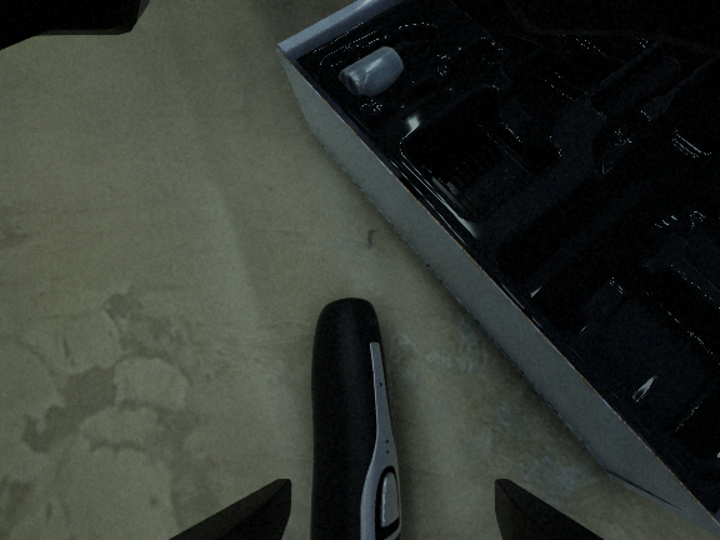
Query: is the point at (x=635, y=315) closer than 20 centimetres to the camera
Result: Yes.
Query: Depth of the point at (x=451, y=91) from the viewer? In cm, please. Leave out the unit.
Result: 15.2
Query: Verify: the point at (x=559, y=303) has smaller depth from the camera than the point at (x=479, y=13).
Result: Yes.
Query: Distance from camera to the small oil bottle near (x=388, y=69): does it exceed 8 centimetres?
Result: Yes.
